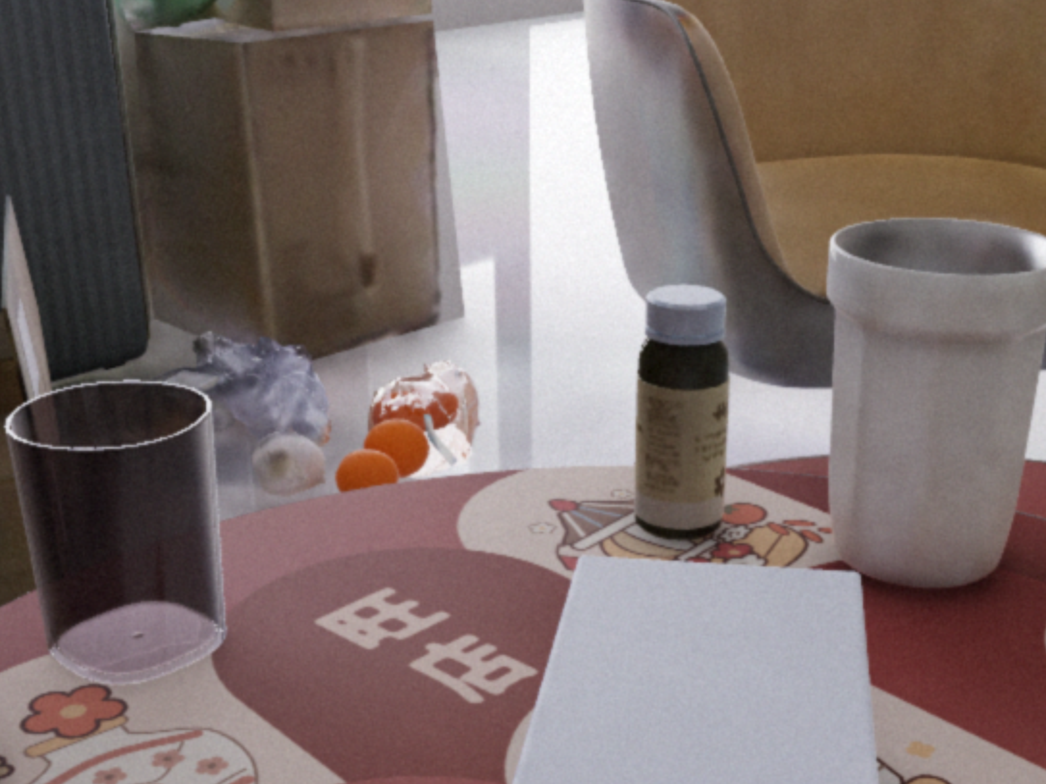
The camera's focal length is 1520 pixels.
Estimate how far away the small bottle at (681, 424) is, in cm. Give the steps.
Real span ≈ 10.8 cm
Opposite edges: (679, 540), (685, 285)
Apparent span = sqrt((685 - 679)^2 + (540 - 285)^2) = 255 px
Distance from the camera = focal length * real span / apparent span = 1520 * 10.8 / 255 = 64.4 cm
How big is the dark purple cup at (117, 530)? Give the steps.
Real span ≈ 11.2 cm
Opposite edges: (105, 381), (130, 683)
Apparent span = sqrt((130 - 105)^2 + (683 - 381)^2) = 303 px
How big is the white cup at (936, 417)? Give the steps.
Real span ≈ 15.2 cm
Opposite edges: (925, 587), (951, 219)
Apparent span = sqrt((951 - 925)^2 + (587 - 219)^2) = 369 px
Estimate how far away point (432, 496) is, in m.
0.692
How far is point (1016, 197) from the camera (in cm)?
122.0
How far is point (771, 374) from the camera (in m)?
1.017
